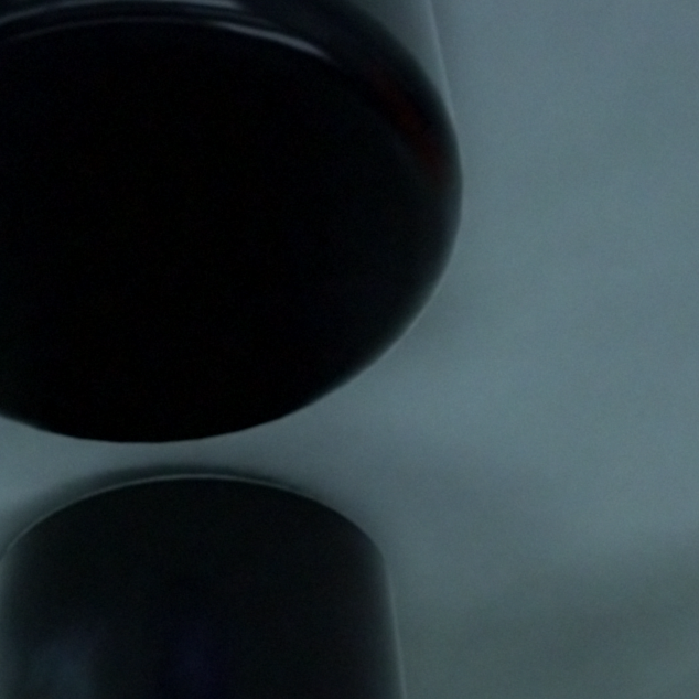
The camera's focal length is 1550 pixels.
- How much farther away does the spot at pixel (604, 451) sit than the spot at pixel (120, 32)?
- 0.093 m
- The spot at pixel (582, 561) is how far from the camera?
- 0.230 m
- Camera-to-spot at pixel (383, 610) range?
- 0.207 m
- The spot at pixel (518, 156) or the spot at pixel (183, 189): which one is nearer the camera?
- The spot at pixel (183, 189)
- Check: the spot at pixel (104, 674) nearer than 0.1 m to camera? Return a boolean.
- False
